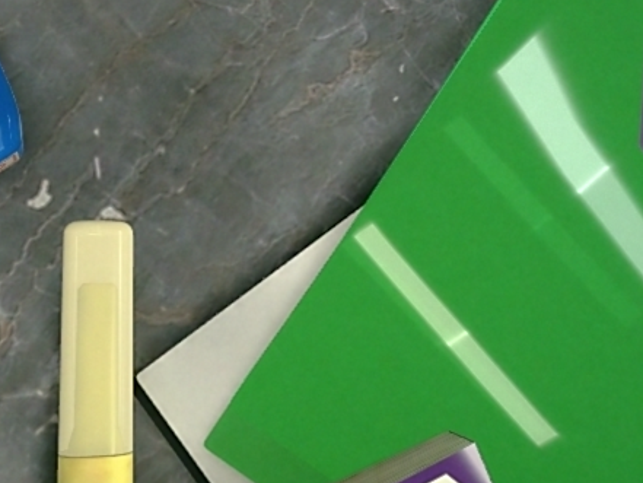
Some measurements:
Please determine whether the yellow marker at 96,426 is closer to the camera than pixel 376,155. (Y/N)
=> Y
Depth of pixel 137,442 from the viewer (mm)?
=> 223 mm
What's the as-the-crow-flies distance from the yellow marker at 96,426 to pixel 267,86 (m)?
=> 0.138 m
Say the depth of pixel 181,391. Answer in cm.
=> 22.5 cm
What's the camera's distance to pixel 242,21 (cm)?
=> 25.5 cm
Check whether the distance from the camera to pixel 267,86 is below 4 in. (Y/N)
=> N
